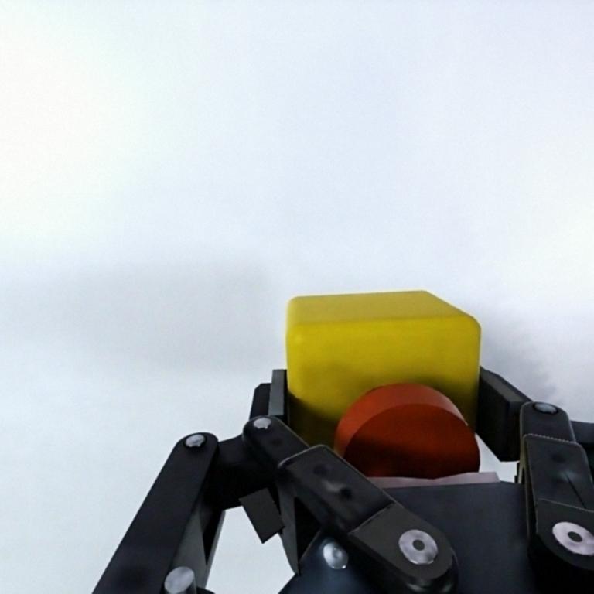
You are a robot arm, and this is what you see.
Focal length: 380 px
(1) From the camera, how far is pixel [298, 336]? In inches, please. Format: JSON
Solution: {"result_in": 5.1}
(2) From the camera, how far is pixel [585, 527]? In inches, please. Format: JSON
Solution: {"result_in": 2.6}
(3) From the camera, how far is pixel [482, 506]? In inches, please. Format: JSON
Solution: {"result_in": 3.1}
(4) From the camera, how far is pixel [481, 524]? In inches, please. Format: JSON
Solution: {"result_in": 3.0}
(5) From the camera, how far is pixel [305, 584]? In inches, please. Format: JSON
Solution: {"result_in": 2.6}
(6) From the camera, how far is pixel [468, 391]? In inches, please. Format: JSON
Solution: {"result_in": 5.3}
